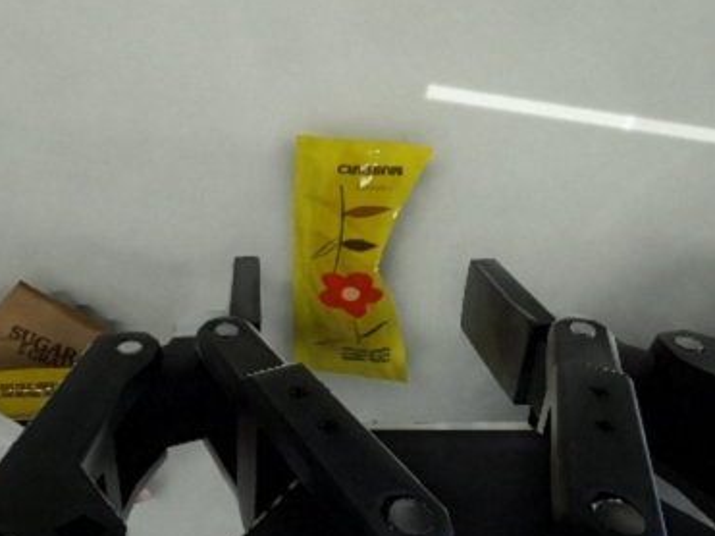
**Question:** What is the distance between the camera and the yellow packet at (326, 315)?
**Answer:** Around 189 millimetres.

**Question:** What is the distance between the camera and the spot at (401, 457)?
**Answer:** Around 94 millimetres.

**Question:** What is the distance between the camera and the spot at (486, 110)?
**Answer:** Around 179 millimetres.

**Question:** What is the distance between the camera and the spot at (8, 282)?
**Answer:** Around 173 millimetres.

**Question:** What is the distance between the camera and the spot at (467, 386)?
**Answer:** Around 218 millimetres.

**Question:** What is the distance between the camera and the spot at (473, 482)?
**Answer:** Around 91 millimetres.

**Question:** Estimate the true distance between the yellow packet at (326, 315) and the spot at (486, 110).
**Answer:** The distance is about 75 millimetres.

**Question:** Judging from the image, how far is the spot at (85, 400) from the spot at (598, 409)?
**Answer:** Roughly 80 millimetres.

